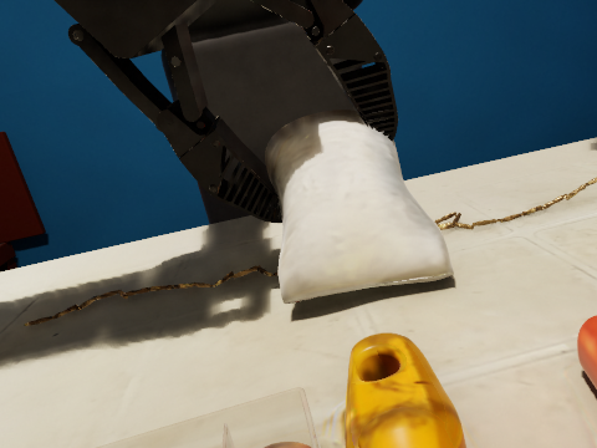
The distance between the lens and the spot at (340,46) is 8.2in.
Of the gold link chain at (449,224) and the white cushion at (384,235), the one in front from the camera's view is the white cushion.
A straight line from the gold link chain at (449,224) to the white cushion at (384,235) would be 3.1in long.
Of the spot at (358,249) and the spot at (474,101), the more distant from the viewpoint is the spot at (474,101).
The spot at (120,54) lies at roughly 7.6in from the camera.
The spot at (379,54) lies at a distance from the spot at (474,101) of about 77.7in.
